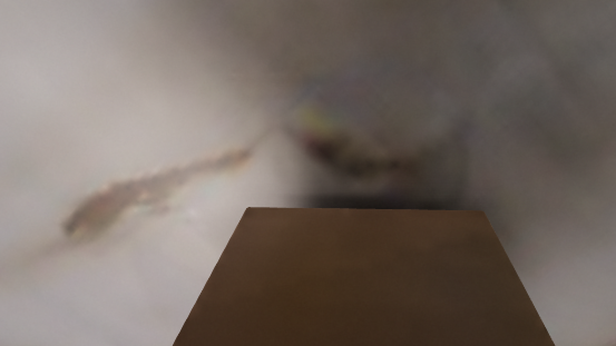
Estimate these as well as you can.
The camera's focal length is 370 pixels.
> Given the point at (300, 83) and the point at (61, 336), return the one closer to the camera. Reply in plain English.
That would be the point at (300, 83).
> Given the point at (80, 13) and the point at (46, 243), return the one closer to the camera. Reply in plain English.
That would be the point at (80, 13).
> Given the point at (390, 313) and the point at (557, 298), return the one closer to the camera. Reply in plain English.
That would be the point at (390, 313).
> What's the camera depth reading for the point at (446, 150)? Reply in plain English.
0.100 m, roughly.
> Between the point at (61, 336) and the point at (557, 298), what's the distance? Reply in plain English.
Just about 0.179 m.
